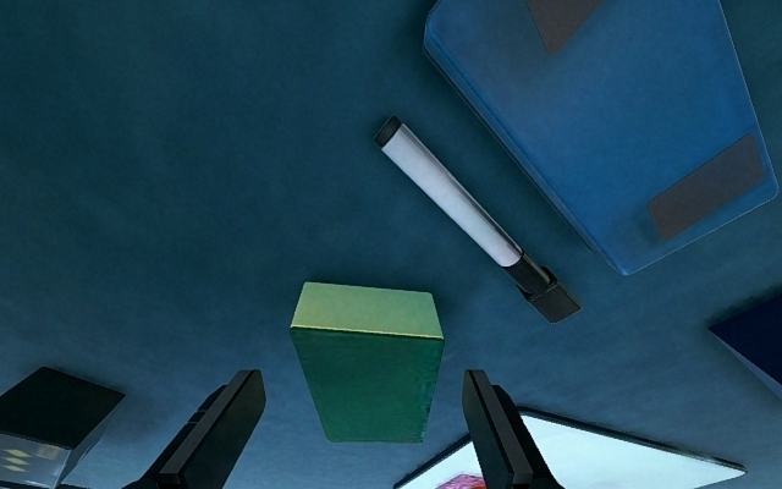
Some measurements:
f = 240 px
Euclidean the black box seen at (x=80, y=412)–the white marker seen at (x=508, y=253)	28.1 cm
the white marker seen at (x=508, y=253) width, estimated	1.1 cm
camera depth of the black box seen at (x=80, y=412)	15.5 cm
